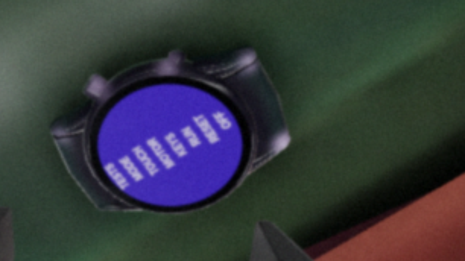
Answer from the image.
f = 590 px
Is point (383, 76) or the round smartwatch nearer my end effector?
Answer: the round smartwatch
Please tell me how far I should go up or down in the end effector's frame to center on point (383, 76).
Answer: up: 1.7 cm
